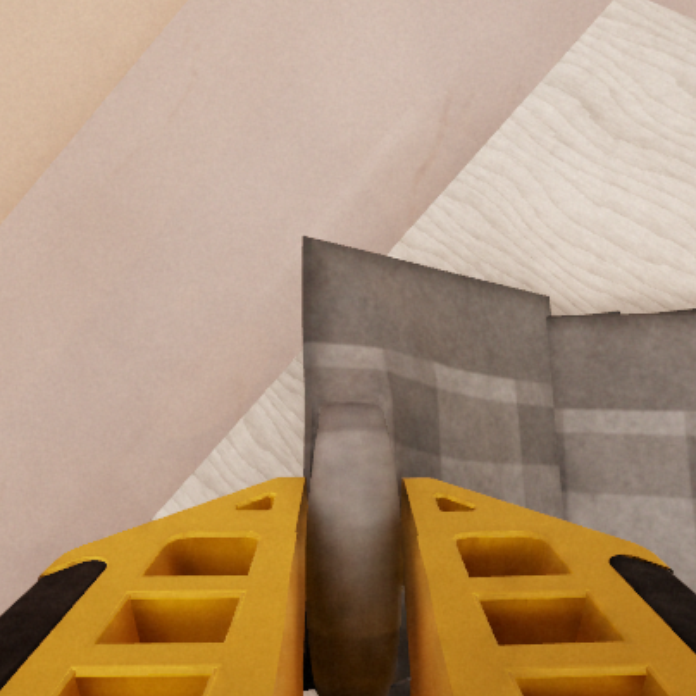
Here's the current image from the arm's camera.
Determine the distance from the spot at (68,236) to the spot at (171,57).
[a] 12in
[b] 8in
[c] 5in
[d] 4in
c
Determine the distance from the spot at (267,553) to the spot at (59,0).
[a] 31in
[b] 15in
b
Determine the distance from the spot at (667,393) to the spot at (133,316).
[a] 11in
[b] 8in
a
